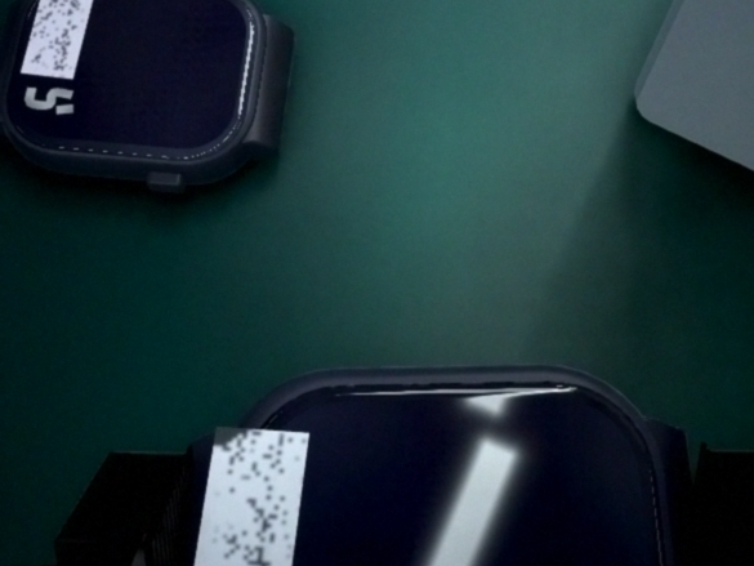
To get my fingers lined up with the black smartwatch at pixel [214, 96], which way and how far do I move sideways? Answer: 4.0 centimeters left
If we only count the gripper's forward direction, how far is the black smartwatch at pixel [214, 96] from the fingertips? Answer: About 8.9 centimeters
